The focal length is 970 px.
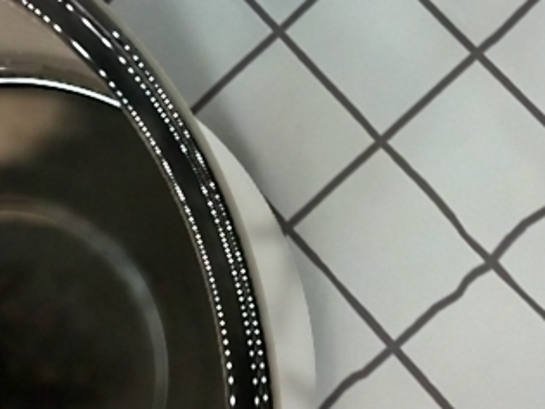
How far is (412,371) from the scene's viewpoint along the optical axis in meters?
0.289

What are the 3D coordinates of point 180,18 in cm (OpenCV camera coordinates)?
(-2.9, -6.0, 31.0)

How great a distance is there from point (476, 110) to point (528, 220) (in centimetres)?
3.6

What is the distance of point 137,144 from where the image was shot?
12.12 inches

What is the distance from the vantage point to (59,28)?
187 mm

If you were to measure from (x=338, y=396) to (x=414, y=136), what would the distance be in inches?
3.18

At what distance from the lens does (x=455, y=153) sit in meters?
0.291

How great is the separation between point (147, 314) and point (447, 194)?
9.8 cm

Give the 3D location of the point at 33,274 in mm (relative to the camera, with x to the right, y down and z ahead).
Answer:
(-76, 22, 310)

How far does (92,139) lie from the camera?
1.019ft

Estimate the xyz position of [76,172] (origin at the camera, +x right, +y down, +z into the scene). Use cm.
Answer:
(-6.2, -1.0, 31.1)

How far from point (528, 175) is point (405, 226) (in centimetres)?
3.9

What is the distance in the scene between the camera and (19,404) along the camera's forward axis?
1.009 ft

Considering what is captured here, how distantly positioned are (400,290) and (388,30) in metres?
0.079

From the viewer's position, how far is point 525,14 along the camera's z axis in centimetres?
29.0

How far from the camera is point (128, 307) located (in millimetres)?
304

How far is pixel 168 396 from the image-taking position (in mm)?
300

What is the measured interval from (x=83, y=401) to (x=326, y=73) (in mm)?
126
